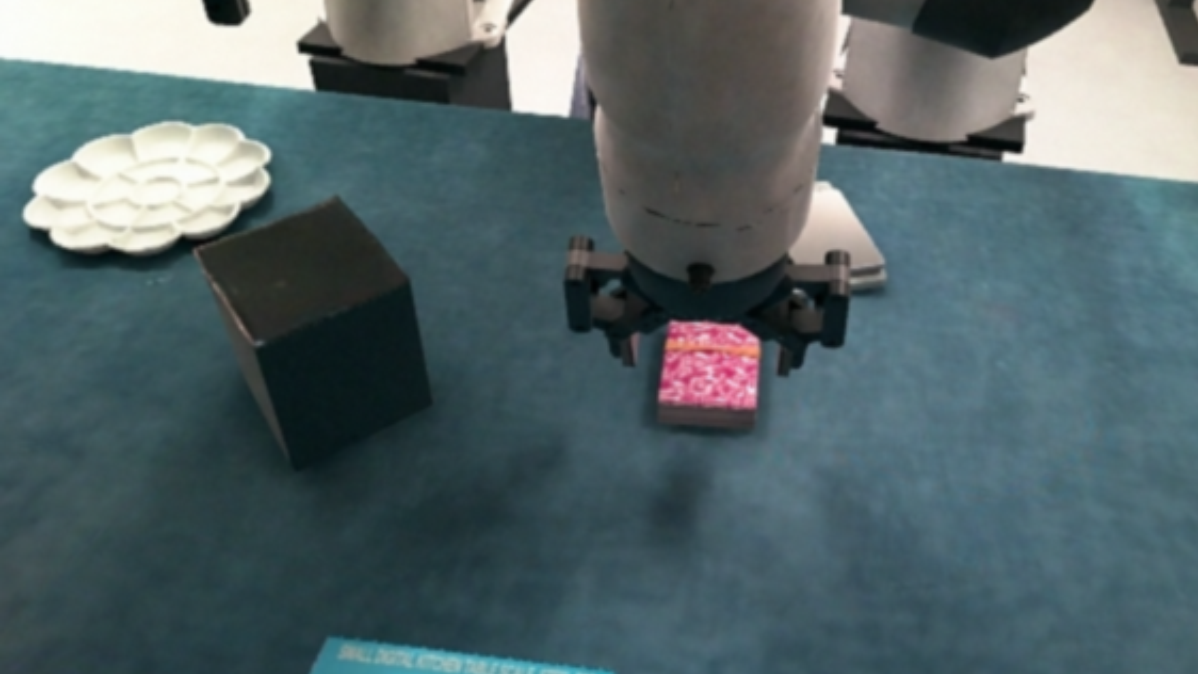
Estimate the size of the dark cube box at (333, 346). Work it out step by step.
True size: about 13.9 cm
Endpoints: (283, 218), (370, 437)
Size in the image = sqrt((370 - 283)^2 + (437 - 218)^2) = 236 px
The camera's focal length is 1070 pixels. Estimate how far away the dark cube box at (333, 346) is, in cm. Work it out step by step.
Distance = focal length * true size / size in the image = 1070 * 13.9 / 236 = 63.0 cm
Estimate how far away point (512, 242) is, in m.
0.79
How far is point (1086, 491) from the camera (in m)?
0.61
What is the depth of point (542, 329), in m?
0.71
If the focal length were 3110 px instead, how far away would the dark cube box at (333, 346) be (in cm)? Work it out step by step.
Distance = focal length * true size / size in the image = 3110 * 13.9 / 236 = 183.2 cm
